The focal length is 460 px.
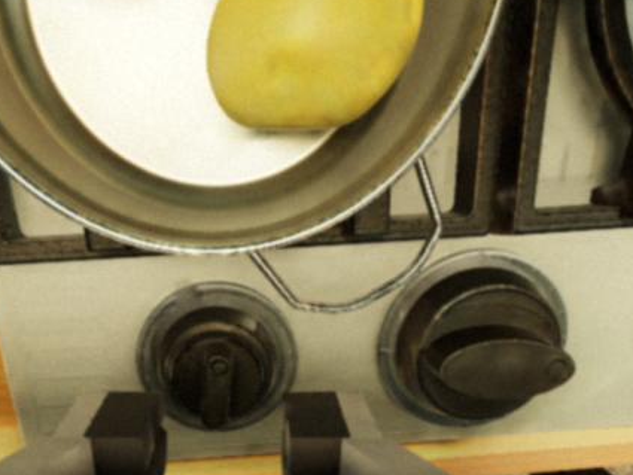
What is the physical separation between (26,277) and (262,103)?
8.9cm

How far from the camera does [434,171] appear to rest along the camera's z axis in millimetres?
141

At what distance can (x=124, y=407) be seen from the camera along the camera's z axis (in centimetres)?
7.2

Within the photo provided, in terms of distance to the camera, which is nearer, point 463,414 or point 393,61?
point 393,61

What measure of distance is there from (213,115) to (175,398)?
7.8 centimetres

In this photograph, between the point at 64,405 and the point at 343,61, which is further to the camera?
the point at 64,405

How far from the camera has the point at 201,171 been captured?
0.357 ft

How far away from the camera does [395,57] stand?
0.088 metres

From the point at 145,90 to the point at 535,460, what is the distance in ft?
0.605

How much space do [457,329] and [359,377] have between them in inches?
1.31

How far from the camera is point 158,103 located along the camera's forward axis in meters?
0.105

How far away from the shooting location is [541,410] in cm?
16.0

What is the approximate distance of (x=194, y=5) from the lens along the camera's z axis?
4.11 inches

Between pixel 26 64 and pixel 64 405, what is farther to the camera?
pixel 64 405

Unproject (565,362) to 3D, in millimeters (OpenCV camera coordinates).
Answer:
(67, 36, 133)

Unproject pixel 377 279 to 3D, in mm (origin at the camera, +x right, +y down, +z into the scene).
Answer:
(17, 14, 142)

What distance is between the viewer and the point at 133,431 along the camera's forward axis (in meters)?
0.066
